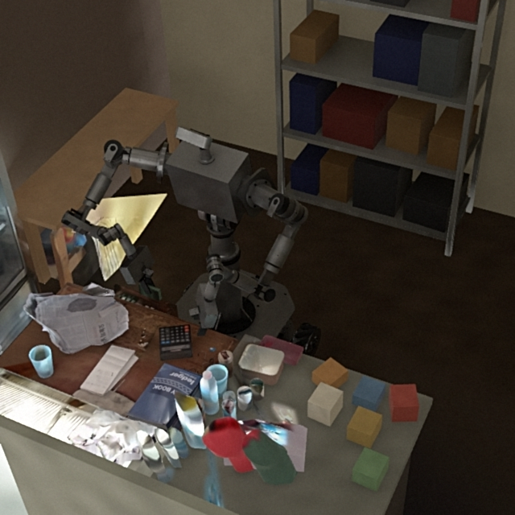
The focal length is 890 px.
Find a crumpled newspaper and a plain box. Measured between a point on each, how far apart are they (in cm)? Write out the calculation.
Crumpled newspaper: pixel (60, 312), depth ≈ 361.9 cm
Plain box: pixel (368, 386), depth ≈ 321.8 cm
Offset in the image plane ≈ 122.2 cm
Depth offset = 361.9 - 321.8 = 40.1 cm
Total distance = sqrt(offset in the image plane^2 + depth offset^2) = sqrt(122.2^2 + 40.1^2) = 128.6 cm
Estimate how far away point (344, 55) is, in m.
4.62
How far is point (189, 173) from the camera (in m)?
3.48
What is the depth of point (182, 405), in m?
2.97
